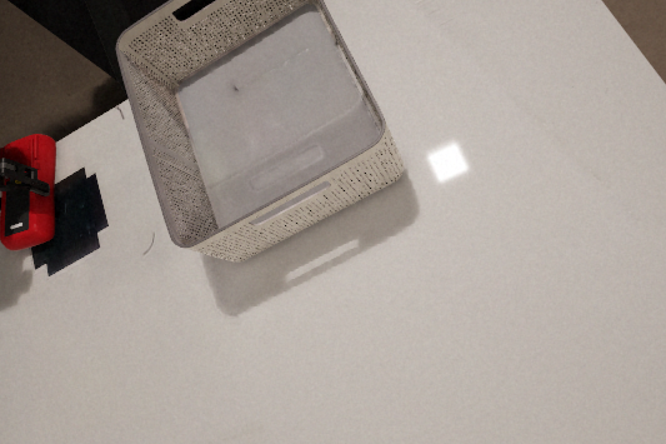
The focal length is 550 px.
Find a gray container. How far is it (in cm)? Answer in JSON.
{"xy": [298, 113], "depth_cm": 80.5}
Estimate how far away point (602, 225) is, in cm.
62.7
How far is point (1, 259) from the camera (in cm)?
93.7
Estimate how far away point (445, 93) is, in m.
0.738
